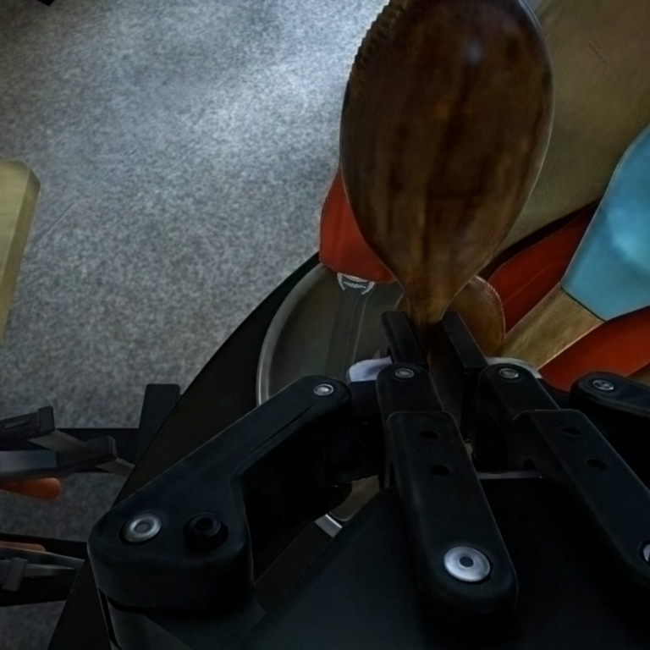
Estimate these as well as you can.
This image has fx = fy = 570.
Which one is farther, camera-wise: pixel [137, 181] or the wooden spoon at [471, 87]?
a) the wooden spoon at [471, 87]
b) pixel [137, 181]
b
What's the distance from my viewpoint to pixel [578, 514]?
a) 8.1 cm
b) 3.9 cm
a
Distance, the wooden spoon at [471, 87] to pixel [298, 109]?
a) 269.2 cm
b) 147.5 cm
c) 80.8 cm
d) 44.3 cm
b
